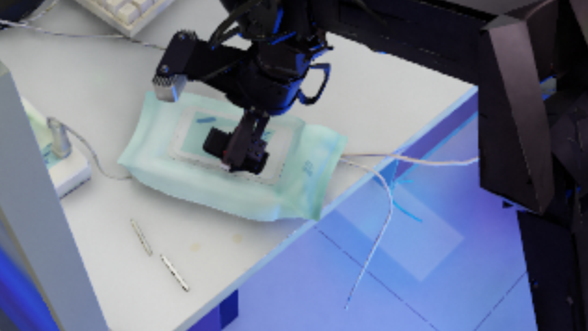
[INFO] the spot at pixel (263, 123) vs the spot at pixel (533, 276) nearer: The spot at pixel (533, 276).
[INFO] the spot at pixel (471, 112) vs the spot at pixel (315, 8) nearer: The spot at pixel (315, 8).
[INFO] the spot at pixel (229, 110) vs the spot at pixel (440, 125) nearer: The spot at pixel (229, 110).
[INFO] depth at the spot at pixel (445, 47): 0.464 meters.
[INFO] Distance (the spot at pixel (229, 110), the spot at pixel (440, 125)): 0.934 meters.
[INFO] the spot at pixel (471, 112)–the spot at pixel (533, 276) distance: 1.353 meters.
